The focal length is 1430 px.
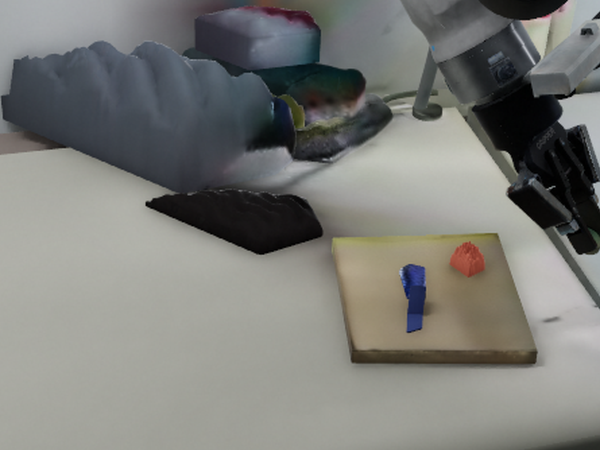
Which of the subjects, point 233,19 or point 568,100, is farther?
point 568,100

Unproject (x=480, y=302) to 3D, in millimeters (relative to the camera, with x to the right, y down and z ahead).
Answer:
(181, 78, 1432)

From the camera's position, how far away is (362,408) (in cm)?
132.0

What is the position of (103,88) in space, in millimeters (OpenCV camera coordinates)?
(-224, -156, 1628)

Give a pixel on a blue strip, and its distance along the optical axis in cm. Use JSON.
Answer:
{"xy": [410, 275], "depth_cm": 146.2}

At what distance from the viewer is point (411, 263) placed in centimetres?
148.4

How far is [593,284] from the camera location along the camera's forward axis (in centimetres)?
149.2

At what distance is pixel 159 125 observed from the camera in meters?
1.592

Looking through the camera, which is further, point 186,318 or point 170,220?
point 170,220

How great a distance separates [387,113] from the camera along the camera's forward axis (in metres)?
1.749

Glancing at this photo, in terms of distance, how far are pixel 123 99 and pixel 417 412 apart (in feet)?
1.757

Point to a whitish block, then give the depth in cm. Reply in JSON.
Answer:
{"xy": [255, 47], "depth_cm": 165.6}

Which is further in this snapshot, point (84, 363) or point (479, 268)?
point (479, 268)

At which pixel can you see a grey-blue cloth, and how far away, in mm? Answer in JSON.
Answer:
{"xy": [229, 138], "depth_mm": 1602}

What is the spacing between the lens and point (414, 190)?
1.633 meters

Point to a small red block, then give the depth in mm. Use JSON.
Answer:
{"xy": [473, 263], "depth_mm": 1464}

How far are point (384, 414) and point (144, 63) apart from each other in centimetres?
53.7

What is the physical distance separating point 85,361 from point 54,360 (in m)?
0.030

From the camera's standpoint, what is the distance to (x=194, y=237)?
1.541m

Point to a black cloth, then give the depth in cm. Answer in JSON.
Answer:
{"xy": [274, 227], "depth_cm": 152.5}

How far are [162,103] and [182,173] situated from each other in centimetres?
8.1

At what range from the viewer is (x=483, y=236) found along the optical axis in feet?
5.020
